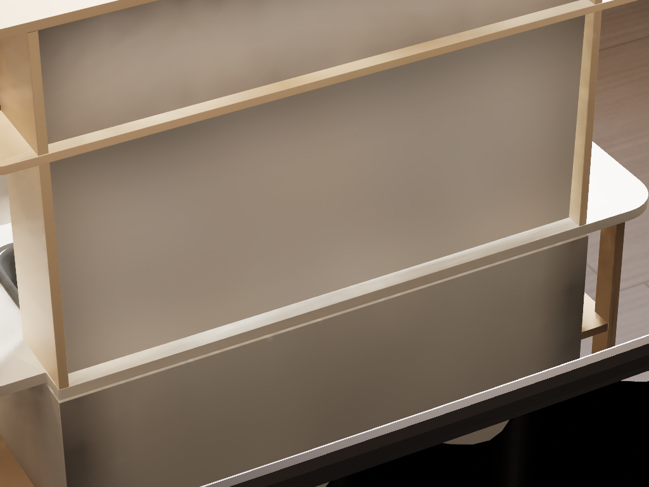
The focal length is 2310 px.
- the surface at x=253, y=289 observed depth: 2.29 m
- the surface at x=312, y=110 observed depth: 2.21 m
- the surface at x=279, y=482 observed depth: 1.35 m
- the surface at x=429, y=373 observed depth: 2.44 m
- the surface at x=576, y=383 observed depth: 1.43 m
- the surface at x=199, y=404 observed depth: 2.30 m
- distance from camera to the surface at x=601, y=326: 2.61 m
